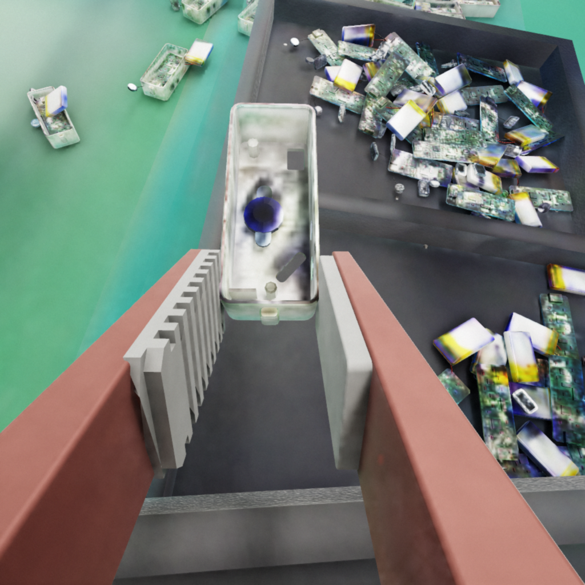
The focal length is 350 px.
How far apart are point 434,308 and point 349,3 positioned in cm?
28.7

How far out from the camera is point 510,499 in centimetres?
2.5

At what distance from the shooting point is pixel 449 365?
21.9 cm

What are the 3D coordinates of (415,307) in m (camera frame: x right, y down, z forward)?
(0.082, 0.010, 0.232)

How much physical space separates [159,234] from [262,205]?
210mm

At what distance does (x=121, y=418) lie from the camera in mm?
38

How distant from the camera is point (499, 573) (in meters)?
0.021

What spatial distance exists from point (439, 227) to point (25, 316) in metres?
0.294

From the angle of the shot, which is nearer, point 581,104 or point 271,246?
point 271,246

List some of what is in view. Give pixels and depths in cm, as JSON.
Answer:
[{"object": "housing", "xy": [270, 225], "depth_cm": 9.5}, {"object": "circuit board", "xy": [503, 447], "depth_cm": 19.5}, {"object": "rectangular slab", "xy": [511, 68], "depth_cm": 32.4}]

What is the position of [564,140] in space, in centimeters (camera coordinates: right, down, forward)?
(23.2, -13.0, 29.8)

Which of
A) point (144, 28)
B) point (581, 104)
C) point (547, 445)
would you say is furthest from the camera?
point (144, 28)

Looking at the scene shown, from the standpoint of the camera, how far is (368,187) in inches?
10.49

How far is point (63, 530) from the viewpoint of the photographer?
2.8cm

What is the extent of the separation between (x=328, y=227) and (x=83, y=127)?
250 mm

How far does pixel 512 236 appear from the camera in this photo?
0.770 ft

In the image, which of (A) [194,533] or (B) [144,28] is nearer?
(A) [194,533]

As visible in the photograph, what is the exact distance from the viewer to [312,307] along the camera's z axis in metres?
0.078
